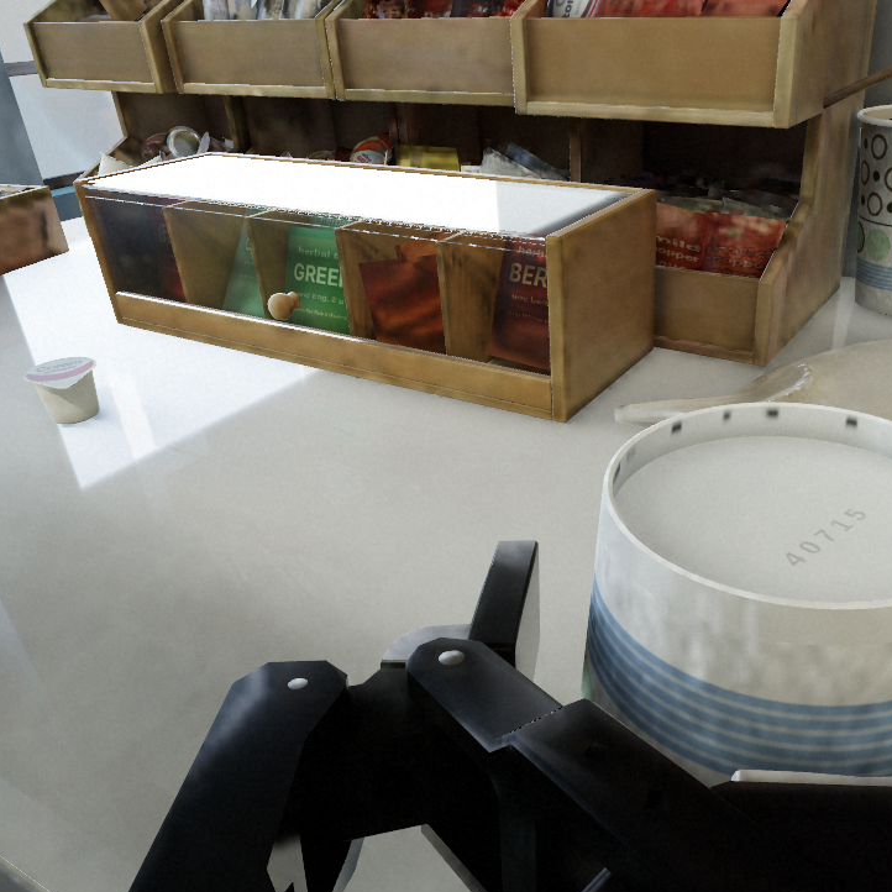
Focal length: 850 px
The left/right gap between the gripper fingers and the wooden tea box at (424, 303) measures 5.0 inches to the left.
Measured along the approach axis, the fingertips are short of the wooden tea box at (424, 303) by 11.7 inches.
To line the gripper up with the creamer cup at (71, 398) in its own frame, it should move 12.3 inches to the left and 1.9 inches down.
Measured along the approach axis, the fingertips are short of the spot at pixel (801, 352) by 14.2 inches.
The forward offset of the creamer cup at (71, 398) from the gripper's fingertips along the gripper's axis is 10.6 inches.
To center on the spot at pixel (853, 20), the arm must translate right.
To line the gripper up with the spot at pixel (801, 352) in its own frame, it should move 3.4 inches to the right and 1.6 inches down.
